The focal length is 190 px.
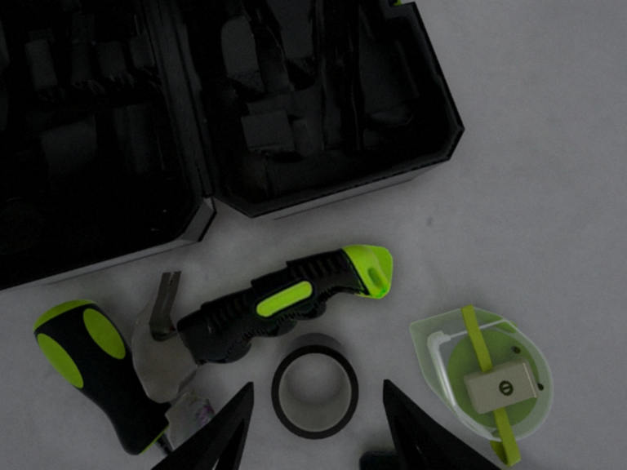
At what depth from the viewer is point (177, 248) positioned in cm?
13.5

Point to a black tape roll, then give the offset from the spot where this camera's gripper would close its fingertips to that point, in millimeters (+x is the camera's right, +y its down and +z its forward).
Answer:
(286, 404), offset (-18, 13, 6)

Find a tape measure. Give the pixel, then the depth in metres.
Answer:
[446,345], 0.103 metres

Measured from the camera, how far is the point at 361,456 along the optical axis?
0.385 feet

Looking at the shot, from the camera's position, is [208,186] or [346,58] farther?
[346,58]

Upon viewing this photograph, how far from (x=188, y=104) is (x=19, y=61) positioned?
130 mm

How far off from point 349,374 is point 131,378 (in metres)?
0.130

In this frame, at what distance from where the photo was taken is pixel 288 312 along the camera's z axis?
0.111m

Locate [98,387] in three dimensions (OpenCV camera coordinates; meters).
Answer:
(-0.119, 0.085, 0.103)

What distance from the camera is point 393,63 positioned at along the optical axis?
122 mm

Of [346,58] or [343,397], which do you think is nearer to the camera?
[343,397]

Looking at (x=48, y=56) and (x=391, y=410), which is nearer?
(x=391, y=410)

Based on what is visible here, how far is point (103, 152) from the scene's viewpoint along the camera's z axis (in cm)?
11.7

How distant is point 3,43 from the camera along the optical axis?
0.122 m

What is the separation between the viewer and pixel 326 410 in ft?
0.380

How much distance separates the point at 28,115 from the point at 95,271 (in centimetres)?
11.1

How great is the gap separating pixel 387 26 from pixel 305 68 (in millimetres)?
56

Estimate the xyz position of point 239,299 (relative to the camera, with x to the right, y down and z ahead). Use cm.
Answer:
(-4.4, 3.9, 11.0)

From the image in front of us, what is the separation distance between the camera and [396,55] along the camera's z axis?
0.122m
